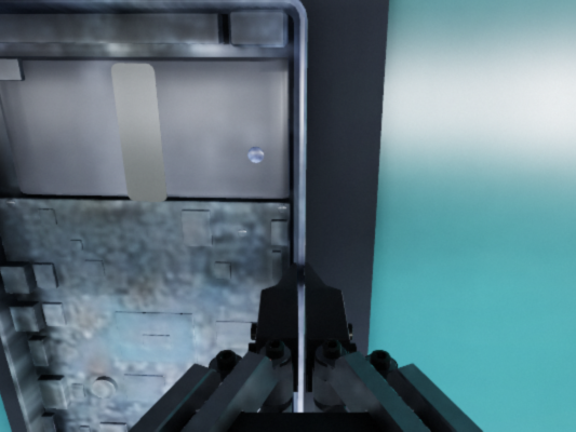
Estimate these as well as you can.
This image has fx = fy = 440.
From where this photo was taken, how far away is pixel (525,294)? Give it in centimeters. Just the number.
24.3
how far away is pixel (416,194) from the camera in this shot
Give it in centimeters. Just the number.
22.3
Am I right that pixel (14,321) is closer to the camera than pixel (96,118), or not? (yes/no)
No.
Okay, pixel (425,117) versus pixel (89,1): which one's closer to the camera?
pixel (89,1)
Is pixel (449,63) less than 10 cm away from where the picture was taken? (yes/no)
No.
